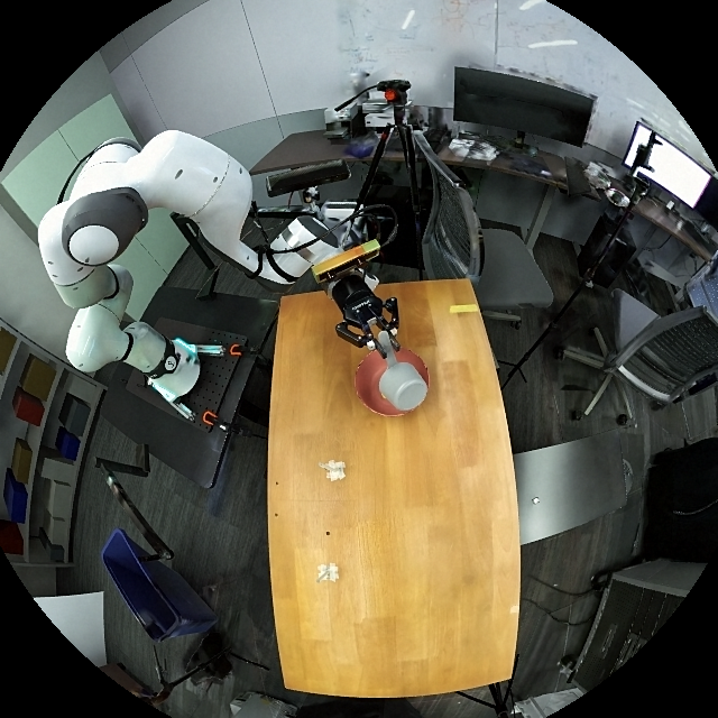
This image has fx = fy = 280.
Input: Range to the grey measuring cup at (405,393)?
A: 0.3 m
B: 0.8 m
C: 0.5 m
D: 0.2 m
Output: C
Input: Tell me how far into the scene the blue bin at (153,582) sits, measured from the camera.
A: 0.6 m
B: 1.2 m
Output: A
Input: Looking at this photo, what's the depth of the point at (523,401)?
A: 4.9 m
B: 2.6 m
C: 1.3 m
Output: C
